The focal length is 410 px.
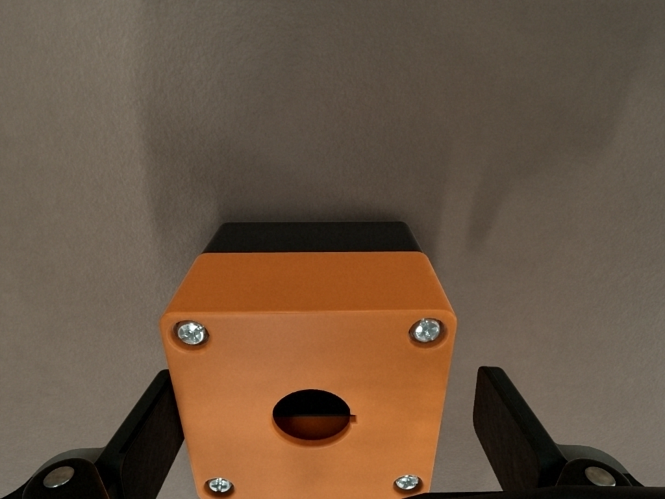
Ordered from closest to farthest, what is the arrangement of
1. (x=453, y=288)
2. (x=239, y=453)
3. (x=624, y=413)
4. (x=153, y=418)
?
(x=153, y=418) → (x=239, y=453) → (x=453, y=288) → (x=624, y=413)

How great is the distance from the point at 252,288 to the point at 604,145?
0.428ft

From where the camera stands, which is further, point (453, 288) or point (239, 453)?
point (453, 288)

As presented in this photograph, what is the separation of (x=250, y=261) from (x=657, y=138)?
0.146m

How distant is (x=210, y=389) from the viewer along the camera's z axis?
0.110 m

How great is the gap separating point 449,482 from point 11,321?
22.8 cm

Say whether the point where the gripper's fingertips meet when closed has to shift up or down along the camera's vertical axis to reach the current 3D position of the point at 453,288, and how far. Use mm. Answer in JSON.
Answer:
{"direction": "up", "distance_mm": 23}

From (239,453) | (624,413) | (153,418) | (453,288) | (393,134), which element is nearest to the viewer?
(153,418)

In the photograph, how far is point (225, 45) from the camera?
0.424 feet

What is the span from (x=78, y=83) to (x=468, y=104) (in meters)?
0.128

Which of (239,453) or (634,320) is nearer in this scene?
(239,453)

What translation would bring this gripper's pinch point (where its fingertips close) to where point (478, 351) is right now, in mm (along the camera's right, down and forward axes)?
(66, 7, 49)

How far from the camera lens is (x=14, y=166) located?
0.475 feet

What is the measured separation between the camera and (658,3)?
126 millimetres

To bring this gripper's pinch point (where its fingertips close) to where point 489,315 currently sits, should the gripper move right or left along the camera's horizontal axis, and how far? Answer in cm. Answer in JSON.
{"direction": "right", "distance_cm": 6.8}

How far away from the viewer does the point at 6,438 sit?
0.205 meters

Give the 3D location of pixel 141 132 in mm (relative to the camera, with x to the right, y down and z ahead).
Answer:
(-65, -40, 140)

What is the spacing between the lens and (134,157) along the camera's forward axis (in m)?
0.144

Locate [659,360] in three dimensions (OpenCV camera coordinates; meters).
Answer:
(0.150, 0.051, 0.190)

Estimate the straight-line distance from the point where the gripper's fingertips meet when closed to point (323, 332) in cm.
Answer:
3.9

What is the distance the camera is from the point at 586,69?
134 millimetres

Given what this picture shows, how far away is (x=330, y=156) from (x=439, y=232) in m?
0.051

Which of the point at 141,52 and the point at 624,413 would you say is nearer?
the point at 141,52

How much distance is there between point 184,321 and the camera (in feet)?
0.334

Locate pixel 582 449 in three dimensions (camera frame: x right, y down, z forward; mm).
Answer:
(55, 44, 91)

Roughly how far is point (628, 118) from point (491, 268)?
0.069 m

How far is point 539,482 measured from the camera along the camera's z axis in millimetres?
86
